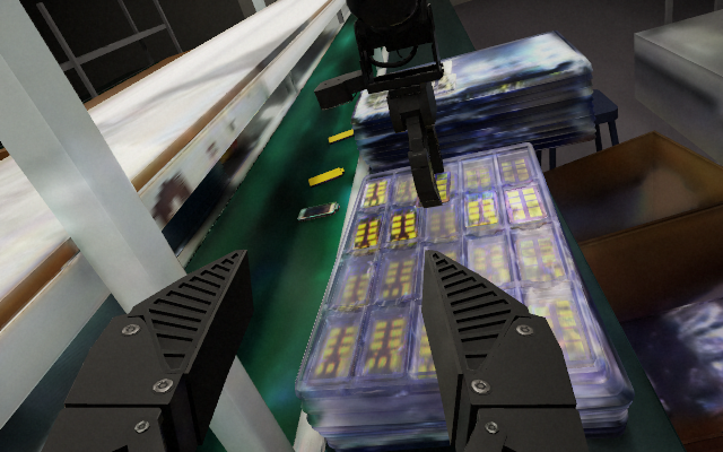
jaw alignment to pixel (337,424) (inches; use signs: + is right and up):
[-0.7, -12.4]
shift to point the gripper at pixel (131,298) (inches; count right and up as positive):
[-6.7, -4.3]
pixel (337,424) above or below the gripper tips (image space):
below
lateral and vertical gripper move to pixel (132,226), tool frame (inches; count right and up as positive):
[-6.3, -1.9]
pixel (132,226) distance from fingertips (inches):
9.0
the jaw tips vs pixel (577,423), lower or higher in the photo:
higher
